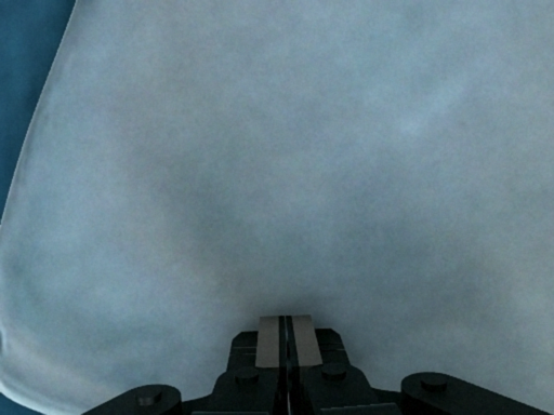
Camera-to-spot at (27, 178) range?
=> About 5.9 in
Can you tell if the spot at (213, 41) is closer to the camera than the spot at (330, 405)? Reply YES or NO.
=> NO
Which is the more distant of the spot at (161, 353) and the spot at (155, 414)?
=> The spot at (161, 353)
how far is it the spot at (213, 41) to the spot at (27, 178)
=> About 2.4 in
